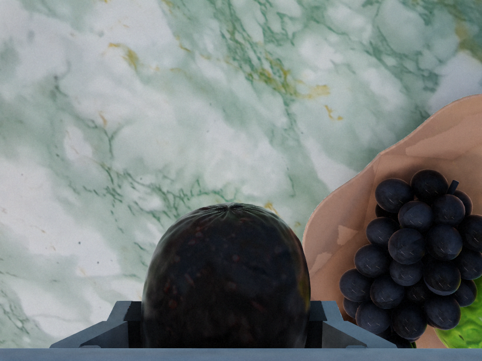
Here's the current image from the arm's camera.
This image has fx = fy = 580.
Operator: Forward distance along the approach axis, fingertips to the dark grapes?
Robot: Around 10.9 cm
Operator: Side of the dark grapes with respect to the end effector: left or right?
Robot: Right
